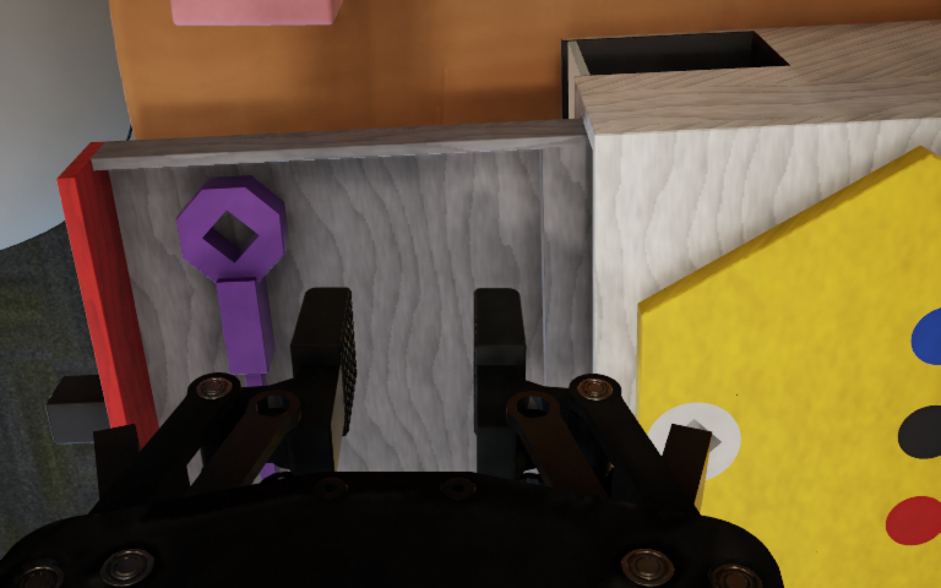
For the fingertips to be even with the surface at (x=885, y=141), the arm must advance 5.0 cm.
For the fingertips to be even with the surface at (x=379, y=172), the arm must advance 7.3 cm.
For the fingertips to be even with the surface at (x=754, y=409), the arm must advance 3.7 cm.
With respect to the gripper tips, the lateral displacement of the surface at (x=754, y=409) is 7.1 cm to the right.
The lateral move that lines the hand up with the surface at (x=885, y=141) is 9.2 cm to the right.
The left/right gap between the gripper fingers and the surface at (x=379, y=172) measures 1.1 cm to the left.
